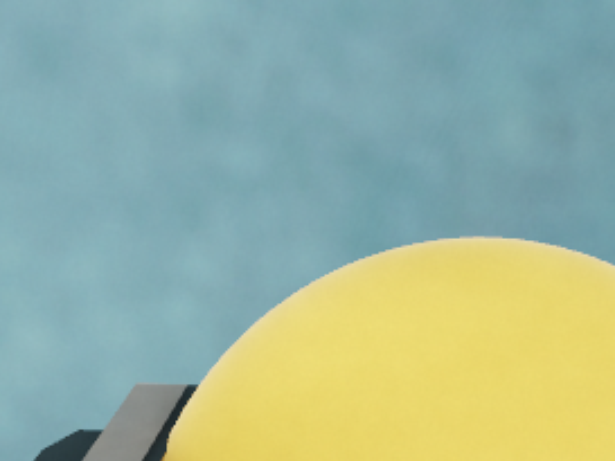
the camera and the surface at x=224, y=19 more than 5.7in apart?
Yes
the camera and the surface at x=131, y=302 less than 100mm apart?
No
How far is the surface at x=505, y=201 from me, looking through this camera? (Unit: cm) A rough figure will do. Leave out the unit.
22
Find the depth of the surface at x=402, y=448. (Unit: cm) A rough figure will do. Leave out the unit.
11
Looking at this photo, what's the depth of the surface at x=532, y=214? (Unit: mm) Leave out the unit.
220
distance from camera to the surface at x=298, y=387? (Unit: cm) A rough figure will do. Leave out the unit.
12
